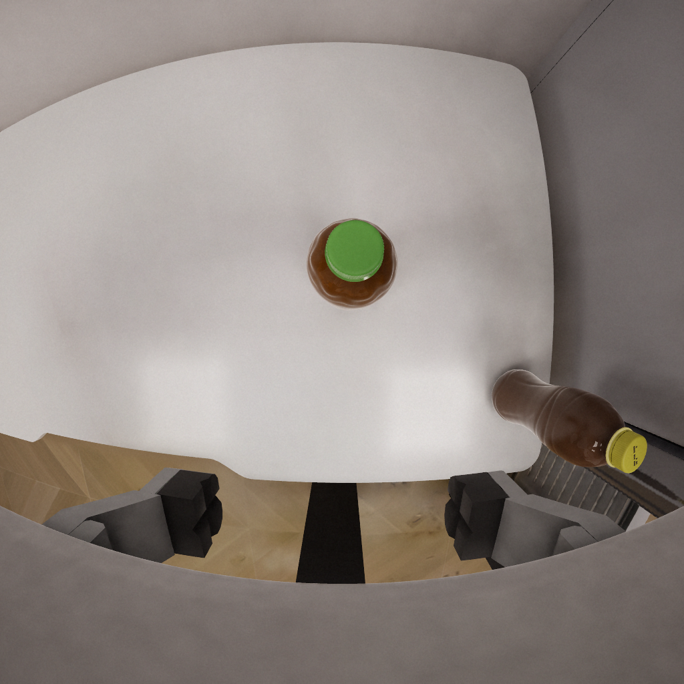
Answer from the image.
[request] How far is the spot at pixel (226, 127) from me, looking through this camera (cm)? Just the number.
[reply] 36.9
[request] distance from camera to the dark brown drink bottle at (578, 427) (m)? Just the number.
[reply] 0.224
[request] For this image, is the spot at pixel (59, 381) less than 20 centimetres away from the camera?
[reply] No
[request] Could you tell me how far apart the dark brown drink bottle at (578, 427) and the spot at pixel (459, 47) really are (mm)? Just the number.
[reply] 531
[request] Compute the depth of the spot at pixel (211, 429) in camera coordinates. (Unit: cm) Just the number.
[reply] 40.2
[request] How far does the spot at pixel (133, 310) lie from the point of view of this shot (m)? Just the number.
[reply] 0.388
